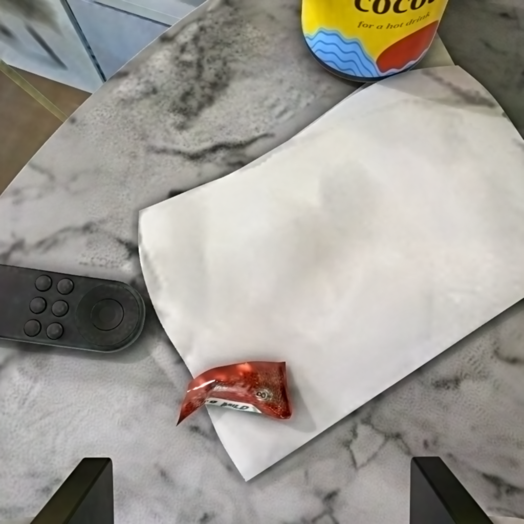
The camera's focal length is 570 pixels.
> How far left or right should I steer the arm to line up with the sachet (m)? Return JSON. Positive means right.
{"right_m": -0.008}
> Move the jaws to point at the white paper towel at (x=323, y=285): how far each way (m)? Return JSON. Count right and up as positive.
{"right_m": 0.033, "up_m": 0.038}
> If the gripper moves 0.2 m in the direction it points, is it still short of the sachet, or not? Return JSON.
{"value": false}
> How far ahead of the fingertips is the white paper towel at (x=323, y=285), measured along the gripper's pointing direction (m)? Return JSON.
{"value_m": 0.152}
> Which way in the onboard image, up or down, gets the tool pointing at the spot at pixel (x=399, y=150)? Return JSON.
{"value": "up"}
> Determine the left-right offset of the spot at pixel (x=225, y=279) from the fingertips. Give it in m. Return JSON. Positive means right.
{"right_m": -0.020}
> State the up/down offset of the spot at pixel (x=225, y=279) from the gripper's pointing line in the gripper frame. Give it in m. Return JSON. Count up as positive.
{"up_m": 0.041}
